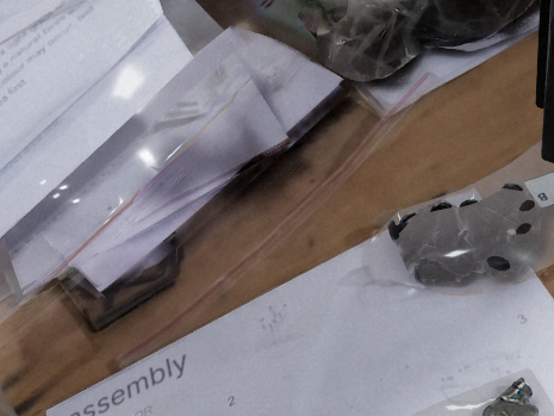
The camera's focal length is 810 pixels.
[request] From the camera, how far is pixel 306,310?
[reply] 48.0 centimetres.
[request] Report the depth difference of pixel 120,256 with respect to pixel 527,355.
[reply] 16.0 centimetres.
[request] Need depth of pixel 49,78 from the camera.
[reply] 50.2 centimetres.
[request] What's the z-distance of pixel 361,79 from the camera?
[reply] 57.6 centimetres.
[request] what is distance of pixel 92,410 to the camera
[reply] 50.1 centimetres.
